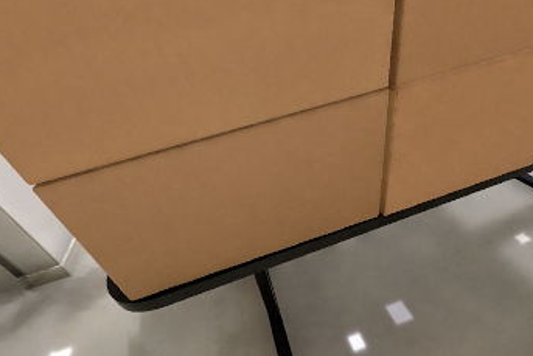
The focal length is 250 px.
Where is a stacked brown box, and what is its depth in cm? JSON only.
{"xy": [209, 224], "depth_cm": 29.9}
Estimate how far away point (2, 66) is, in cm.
18.2
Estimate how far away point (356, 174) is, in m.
0.320
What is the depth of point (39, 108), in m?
0.200
